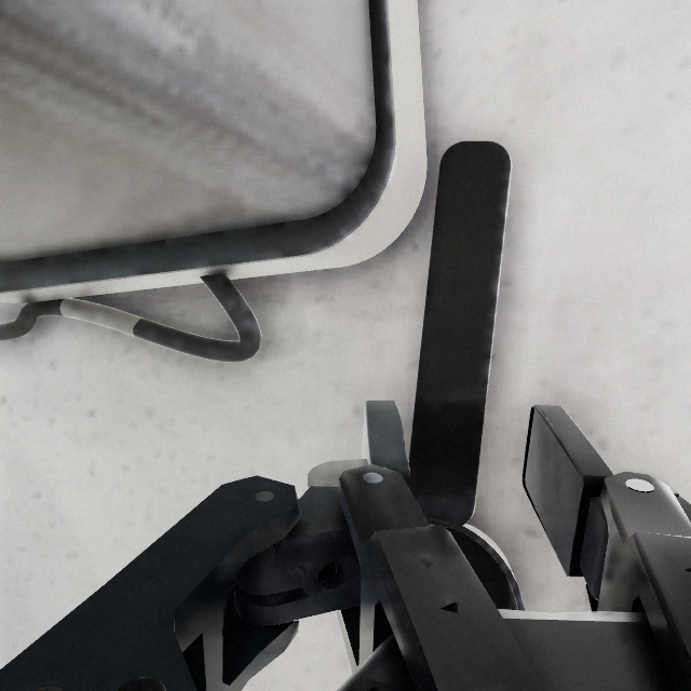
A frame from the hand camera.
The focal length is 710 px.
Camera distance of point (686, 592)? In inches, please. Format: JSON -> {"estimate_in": 3.5}
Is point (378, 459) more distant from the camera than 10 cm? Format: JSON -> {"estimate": true}
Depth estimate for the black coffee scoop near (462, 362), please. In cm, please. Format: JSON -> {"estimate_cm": 16.9}
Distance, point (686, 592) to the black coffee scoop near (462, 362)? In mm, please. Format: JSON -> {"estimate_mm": 86}
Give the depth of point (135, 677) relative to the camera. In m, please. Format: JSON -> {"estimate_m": 0.077}
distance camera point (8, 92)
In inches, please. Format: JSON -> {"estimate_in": 3.4}
